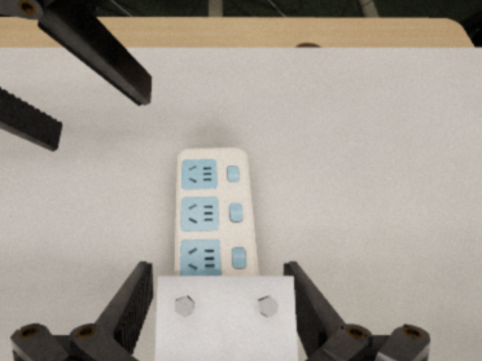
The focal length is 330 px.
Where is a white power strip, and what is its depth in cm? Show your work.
Location: (214, 184)
Edges: (176, 211), (252, 211)
Size in the image = 252 − 176 = 76 px
Actual size ≈ 6.8 cm
Depth = focal length × actual size ÷ size in the image = 330 × 6.8 ÷ 76 = 29.5 cm
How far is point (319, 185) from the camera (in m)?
0.341
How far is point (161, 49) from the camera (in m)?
0.439
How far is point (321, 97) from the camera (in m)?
0.401
